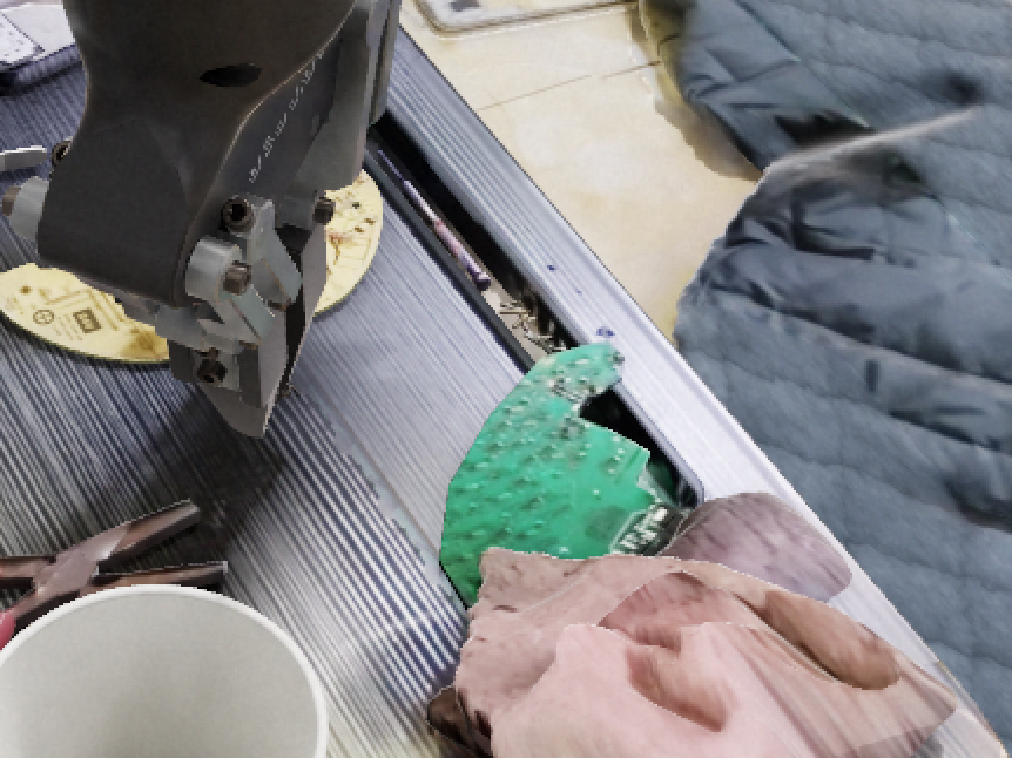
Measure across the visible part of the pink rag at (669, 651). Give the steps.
Real size ≈ 13.0 cm
Edges: (481, 586), (924, 740)
Apparent size = sqrt((924 - 481)^2 + (740 - 586)^2) = 469 px
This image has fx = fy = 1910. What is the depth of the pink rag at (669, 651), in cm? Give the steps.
Distance = focal length * real size / apparent size = 1910 * 13.0 / 469 = 52.9 cm
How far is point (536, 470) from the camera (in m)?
0.59
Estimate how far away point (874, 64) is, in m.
1.12
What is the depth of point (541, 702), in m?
0.49
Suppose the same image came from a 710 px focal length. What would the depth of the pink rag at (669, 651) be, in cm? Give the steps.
Distance = focal length * real size / apparent size = 710 * 13.0 / 469 = 19.7 cm
